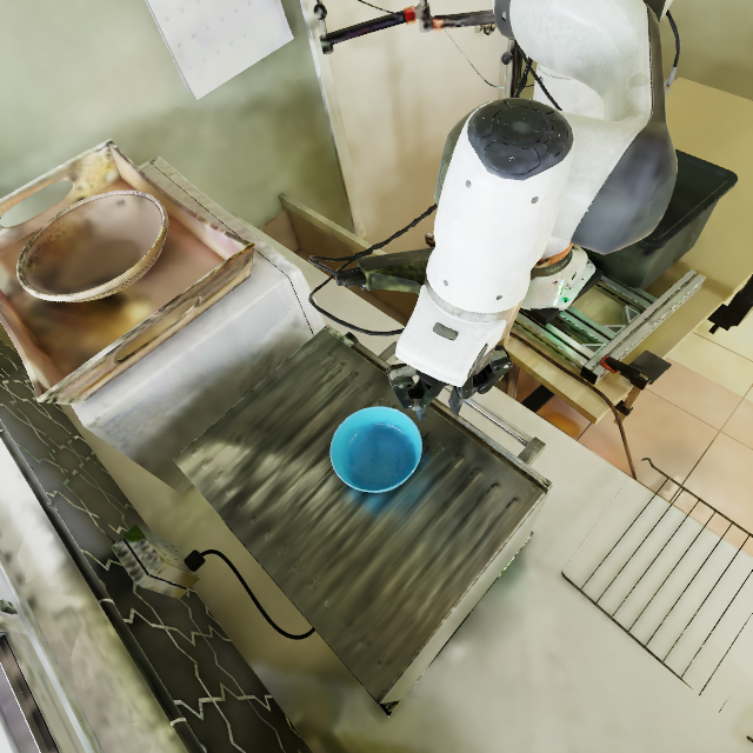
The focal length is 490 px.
<question>Quick one: is the blue bowl under 300 millimeters wide?</question>
<answer>Yes.</answer>
<question>Depth-wise, which is further back, the blue bowl or the brown oval container at (x=130, y=221)?</question>
<answer>The brown oval container.</answer>
